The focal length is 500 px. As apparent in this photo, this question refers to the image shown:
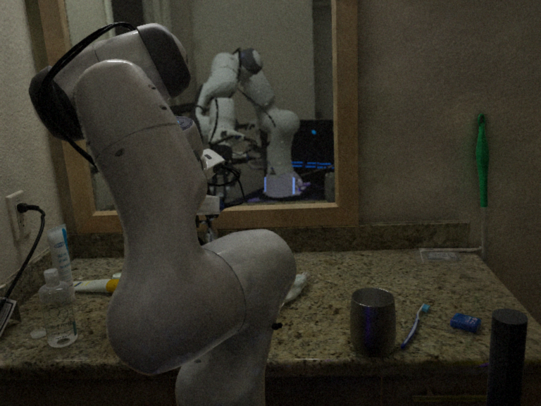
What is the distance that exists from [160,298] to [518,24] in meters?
1.22

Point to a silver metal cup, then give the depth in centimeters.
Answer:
(370, 303), 98.0 centimeters

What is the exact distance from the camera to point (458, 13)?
1279 mm

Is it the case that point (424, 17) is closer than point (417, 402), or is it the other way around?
point (417, 402)

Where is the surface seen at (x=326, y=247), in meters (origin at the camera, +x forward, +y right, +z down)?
(1.454, 0.163, 0.130)

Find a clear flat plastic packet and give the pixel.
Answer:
(419, 255)

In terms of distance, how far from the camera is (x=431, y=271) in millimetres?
1292

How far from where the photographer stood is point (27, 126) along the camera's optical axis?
1.32 meters

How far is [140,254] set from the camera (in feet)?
1.71

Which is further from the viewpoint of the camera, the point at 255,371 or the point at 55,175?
the point at 55,175

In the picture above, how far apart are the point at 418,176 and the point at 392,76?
28.8 cm

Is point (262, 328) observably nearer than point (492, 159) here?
Yes

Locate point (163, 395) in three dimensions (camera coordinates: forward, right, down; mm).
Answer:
(1008, -217, 388)

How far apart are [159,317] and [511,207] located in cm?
122.3

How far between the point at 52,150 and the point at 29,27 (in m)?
0.33

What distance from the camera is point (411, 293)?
3.859ft

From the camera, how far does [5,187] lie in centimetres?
121.5

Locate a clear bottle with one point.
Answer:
[56, 316]

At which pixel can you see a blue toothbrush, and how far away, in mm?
(426, 309), 1079 mm

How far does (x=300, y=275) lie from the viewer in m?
1.21

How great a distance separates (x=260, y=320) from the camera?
583 millimetres
